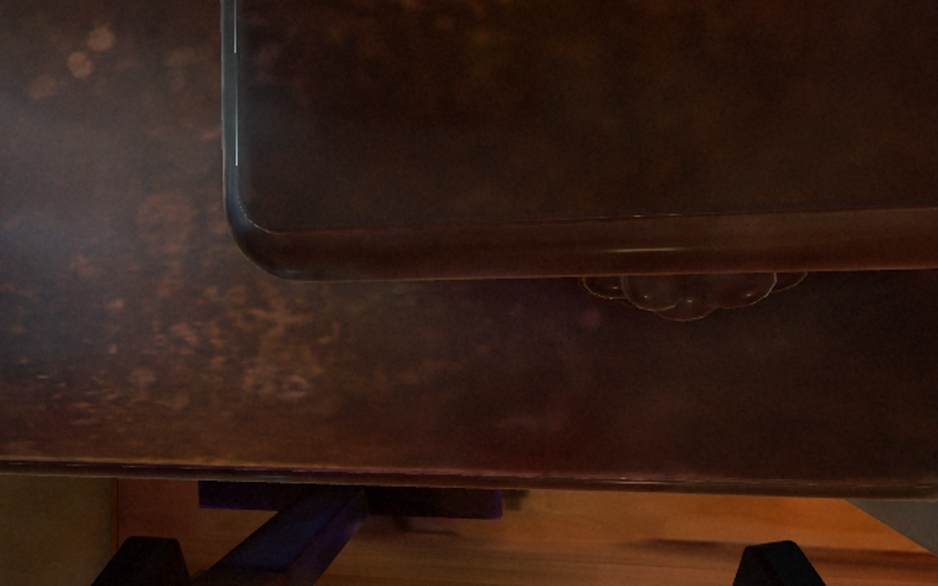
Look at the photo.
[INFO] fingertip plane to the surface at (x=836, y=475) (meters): 0.091
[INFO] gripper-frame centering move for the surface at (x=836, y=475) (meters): 0.151 to the right / 0.075 down
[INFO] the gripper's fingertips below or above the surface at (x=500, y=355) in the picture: below
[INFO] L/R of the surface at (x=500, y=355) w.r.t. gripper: right
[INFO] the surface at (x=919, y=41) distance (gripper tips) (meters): 0.125
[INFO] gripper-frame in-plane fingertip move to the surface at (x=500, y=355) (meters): 0.015 to the right / 0.039 down
